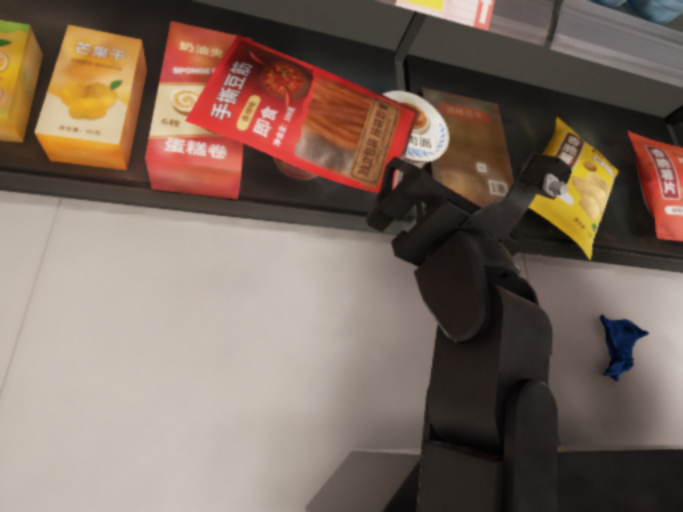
further back: the orange snack box at <96, 99> or the blue cloth at <618, 336>	the blue cloth
further back: the spot at <130, 72> or the spot at <530, 391>	the spot at <130, 72>
further back: the spot at <431, 287> or the spot at <38, 62>	the spot at <38, 62>
further back: the spot at <439, 135> or the spot at <639, 479>	the spot at <439, 135>
the orange snack box at <96, 99> / the blue cloth at <618, 336> distance	0.949 m
camera range to the spot at <344, 170>	0.515 m
